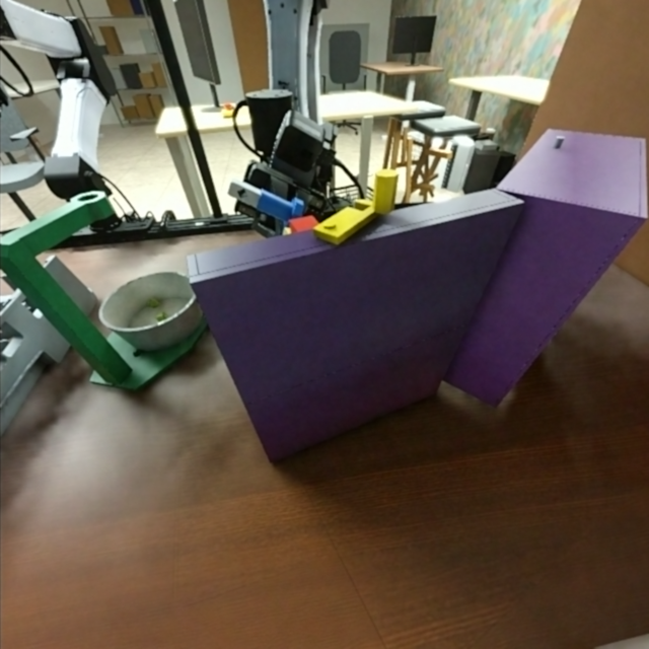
From the camera's viewpoint, the closer of the case at (282, 320) and the mortar at (123, 318) is the case.
The crank at (270, 205) appears at a camera distance of 26.5 centimetres.
Relative to the camera, the spot at (592, 169) sits at a depth of 24.0 centimetres.
From the viewpoint of this photo, the spot at (529, 327) is 26.3 centimetres away.
From the camera's viewpoint, the closer of the spot at (22, 450) and the spot at (370, 116) is the spot at (22, 450).
The spot at (565, 341) has a depth from the camera of 43.4 centimetres.
